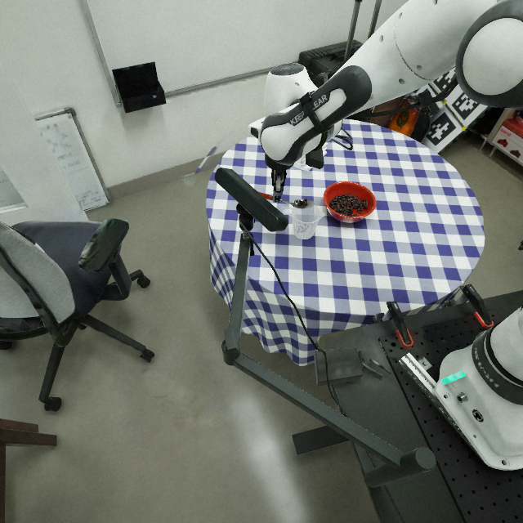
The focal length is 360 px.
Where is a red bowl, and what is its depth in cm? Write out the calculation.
Location: (339, 187)
Edge pixels: (323, 201), (375, 201)
Span in the image = 375 - 323 = 52 px
Actual span ≈ 16.3 cm
Distance from the camera = focal length * actual span / span in the image = 360 * 16.3 / 52 = 112.8 cm
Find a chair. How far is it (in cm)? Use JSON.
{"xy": [18, 424], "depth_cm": 118.5}
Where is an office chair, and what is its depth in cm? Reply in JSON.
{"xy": [44, 286], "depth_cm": 104.4}
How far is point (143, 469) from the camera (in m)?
1.362
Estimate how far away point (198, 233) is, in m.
2.064
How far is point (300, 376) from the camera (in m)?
1.583
